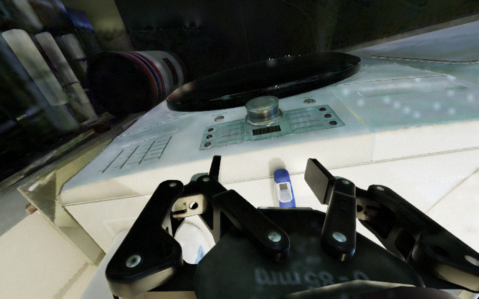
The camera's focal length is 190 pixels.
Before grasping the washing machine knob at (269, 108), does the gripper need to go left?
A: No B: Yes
A: No
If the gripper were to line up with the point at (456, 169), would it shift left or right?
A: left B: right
B: right
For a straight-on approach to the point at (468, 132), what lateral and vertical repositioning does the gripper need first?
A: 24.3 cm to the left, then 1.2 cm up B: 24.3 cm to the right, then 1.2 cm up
B: 24.3 cm to the right, then 1.2 cm up
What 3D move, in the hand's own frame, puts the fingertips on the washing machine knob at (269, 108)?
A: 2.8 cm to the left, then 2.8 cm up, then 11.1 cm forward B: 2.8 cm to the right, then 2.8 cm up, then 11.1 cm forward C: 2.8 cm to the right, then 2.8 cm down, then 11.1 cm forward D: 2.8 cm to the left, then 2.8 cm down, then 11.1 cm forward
B: 2.8 cm to the right, then 2.8 cm up, then 11.1 cm forward
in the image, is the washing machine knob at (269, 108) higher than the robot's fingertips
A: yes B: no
A: yes
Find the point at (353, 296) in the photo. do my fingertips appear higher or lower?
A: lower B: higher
B: higher
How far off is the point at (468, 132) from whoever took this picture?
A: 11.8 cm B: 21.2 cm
B: 21.2 cm
